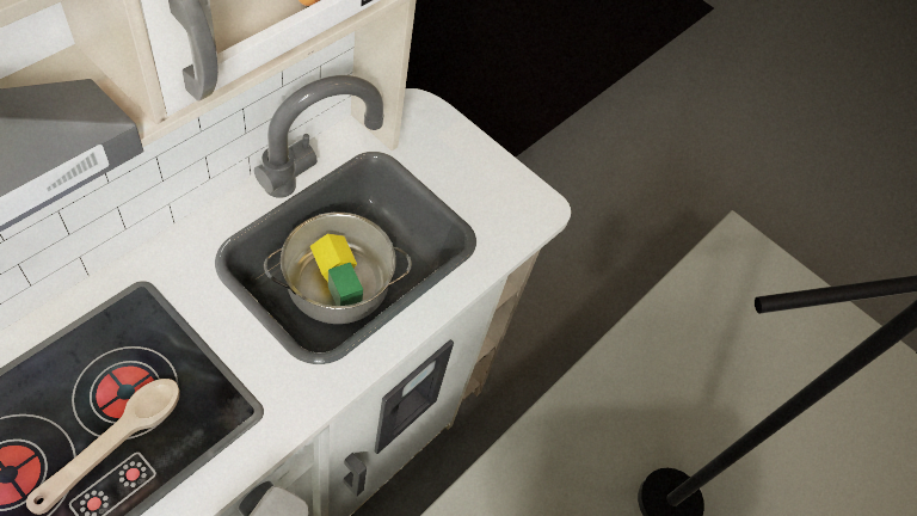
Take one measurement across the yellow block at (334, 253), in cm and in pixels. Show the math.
True span ≈ 3.8 cm
Edges: (317, 262), (348, 247)
Span in pixels = √((348 − 317)² + (262 − 247)²) = 34 px
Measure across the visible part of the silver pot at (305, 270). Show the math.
True span ≈ 12.4 cm
Edges: (297, 306), (378, 225)
Span in pixels = √((378 − 297)² + (306 − 225)²) = 115 px
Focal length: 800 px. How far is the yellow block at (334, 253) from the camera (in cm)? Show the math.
Depth = focal length × true span ÷ span in pixels = 800 × 3.8 ÷ 34 = 89.4 cm
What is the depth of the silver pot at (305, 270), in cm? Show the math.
Depth = focal length × true span ÷ span in pixels = 800 × 12.4 ÷ 115 = 86.3 cm
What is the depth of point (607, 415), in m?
0.913
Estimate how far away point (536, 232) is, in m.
0.892
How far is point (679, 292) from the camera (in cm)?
101.8
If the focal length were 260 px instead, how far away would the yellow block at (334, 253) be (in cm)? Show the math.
Depth = focal length × true span ÷ span in pixels = 260 × 3.8 ÷ 34 = 29.1 cm
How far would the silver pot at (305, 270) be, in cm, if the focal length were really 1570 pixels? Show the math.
Depth = focal length × true span ÷ span in pixels = 1570 × 12.4 ÷ 115 = 169.3 cm
